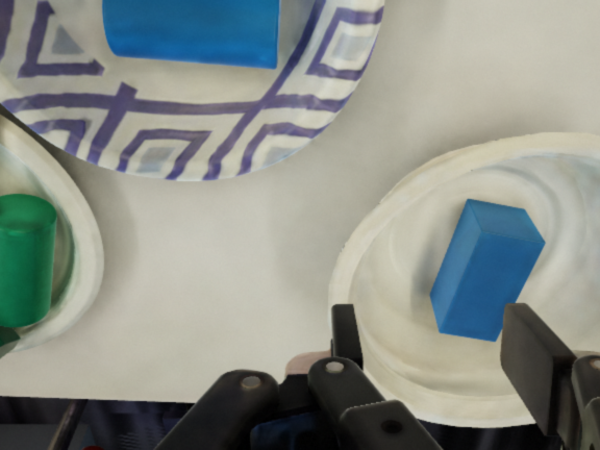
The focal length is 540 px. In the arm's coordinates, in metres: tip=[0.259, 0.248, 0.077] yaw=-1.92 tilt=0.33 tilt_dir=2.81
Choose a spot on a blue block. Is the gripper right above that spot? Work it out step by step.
Blue block: pixel (493, 277)
Where the gripper would land: (391, 193)
Offset right in the image ≈ 0.046 m
Offset up in the image ≈ -0.033 m
Image right, in the arm's axes = (cos(yaw), sin(yaw)) = (cos(-1.92), sin(-1.92)) = (-0.342, -0.940)
Image up, in the arm's axes = (-sin(yaw), cos(yaw)) = (0.940, -0.342)
Move = offset right × image right + offset up × image up = 0.046 × (-0.342, -0.940) + (-0.033) × (0.940, -0.342) = (-0.047, -0.032) m
Goal = tip + move = (0.259, 0.248) + (-0.047, -0.032) = (0.212, 0.216) m
Distance to move = √((-0.047)² + (-0.032)²) = 0.057 m
Lined up (within 0.02 m)? 0.057 ≥ 0.02, so no
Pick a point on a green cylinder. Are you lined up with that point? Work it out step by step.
Green cylinder: pixel (22, 257)
Where the gripper would land: (391, 193)
Offset right in the image ≈ -0.165 m
Offset up in the image ≈ -0.023 m
Image right, in the arm's axes = (cos(yaw), sin(yaw)) = (cos(-1.92), sin(-1.92)) = (-0.342, -0.940)
Image up, in the arm's axes = (-sin(yaw), cos(yaw)) = (0.940, -0.342)
Move = offset right × image right + offset up × image up = -0.165 × (-0.342, -0.940) + (-0.023) × (0.940, -0.342) = (0.035, 0.163) m
Goal = tip + move = (0.259, 0.248) + (0.035, 0.163) = (0.294, 0.411) m
Distance to move = √(0.035² + 0.163²) = 0.167 m
Lined up (within 0.02 m)? 0.167 ≥ 0.02, so no
